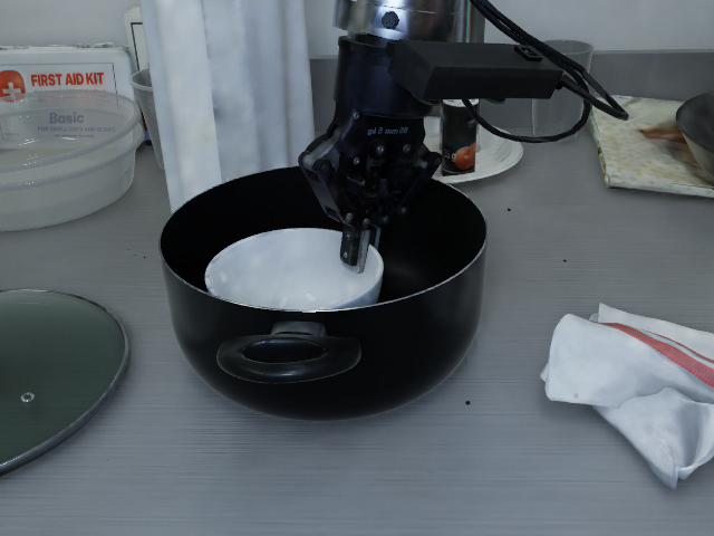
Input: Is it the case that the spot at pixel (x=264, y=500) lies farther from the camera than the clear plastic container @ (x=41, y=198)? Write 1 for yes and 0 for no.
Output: 0
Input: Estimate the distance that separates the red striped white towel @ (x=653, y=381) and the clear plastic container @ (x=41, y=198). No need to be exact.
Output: 24 inches.
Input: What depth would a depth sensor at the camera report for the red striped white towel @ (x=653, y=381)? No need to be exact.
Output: 20 inches.
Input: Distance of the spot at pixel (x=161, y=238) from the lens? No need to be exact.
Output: 23 inches.
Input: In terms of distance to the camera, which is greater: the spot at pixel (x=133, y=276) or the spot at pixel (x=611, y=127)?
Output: The spot at pixel (x=611, y=127).
